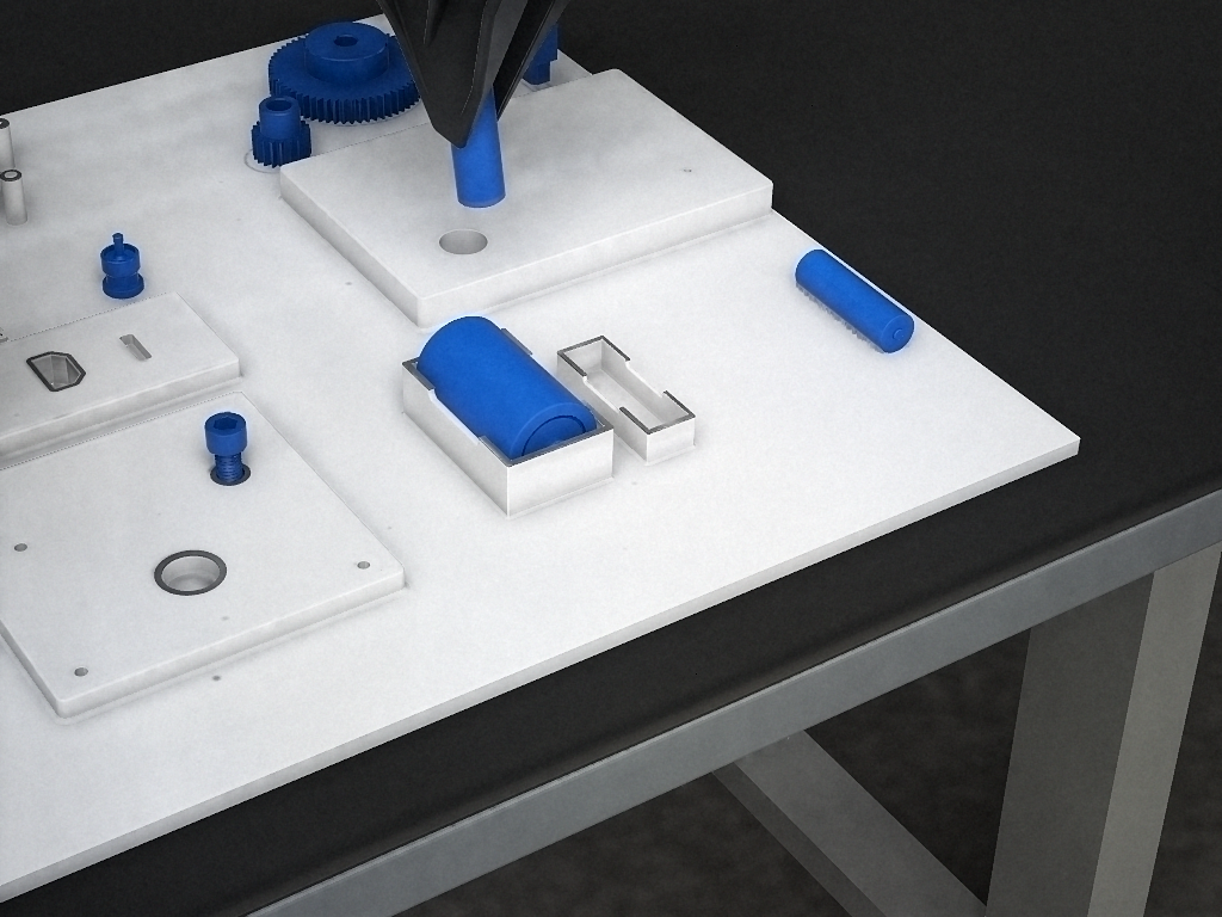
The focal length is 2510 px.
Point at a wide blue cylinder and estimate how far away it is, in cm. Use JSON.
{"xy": [522, 426], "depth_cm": 76.8}
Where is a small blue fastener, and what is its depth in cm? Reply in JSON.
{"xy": [226, 436], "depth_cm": 76.4}
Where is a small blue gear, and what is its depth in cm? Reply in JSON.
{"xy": [276, 140], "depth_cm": 94.3}
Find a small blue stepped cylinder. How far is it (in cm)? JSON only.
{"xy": [116, 259], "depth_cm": 86.8}
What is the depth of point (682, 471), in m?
0.800
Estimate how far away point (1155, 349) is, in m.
0.874
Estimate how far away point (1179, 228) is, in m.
0.939
